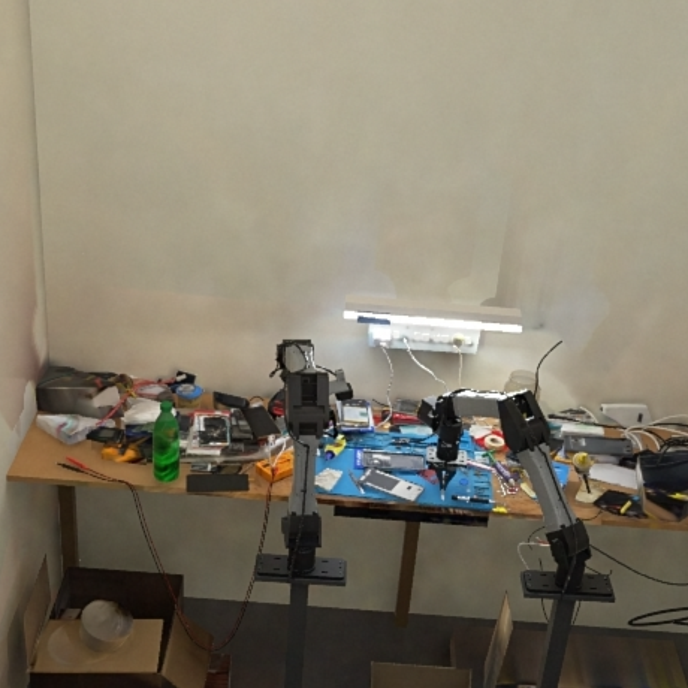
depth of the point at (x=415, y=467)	10.3 feet
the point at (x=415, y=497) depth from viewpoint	9.9 feet
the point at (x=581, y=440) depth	10.7 feet
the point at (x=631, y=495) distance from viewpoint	10.2 feet
